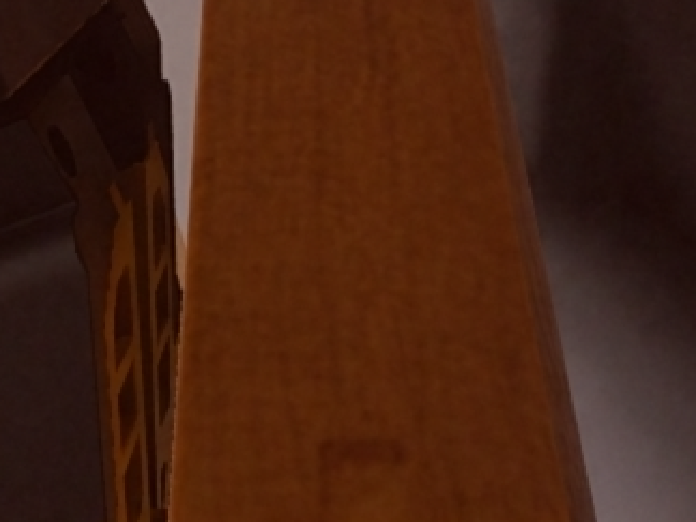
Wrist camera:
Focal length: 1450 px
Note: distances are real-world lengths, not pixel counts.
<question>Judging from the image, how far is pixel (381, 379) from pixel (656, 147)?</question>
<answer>Going straight from pixel (381, 379) to pixel (656, 147) covers 156 mm.</answer>
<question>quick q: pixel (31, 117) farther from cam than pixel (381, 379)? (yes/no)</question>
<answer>Yes.</answer>
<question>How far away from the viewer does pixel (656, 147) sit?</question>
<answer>The z-distance from the camera to pixel (656, 147) is 224 mm.</answer>
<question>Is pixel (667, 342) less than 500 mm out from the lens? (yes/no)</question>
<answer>Yes.</answer>
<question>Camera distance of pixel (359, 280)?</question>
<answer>The range from the camera to pixel (359, 280) is 82 mm.</answer>
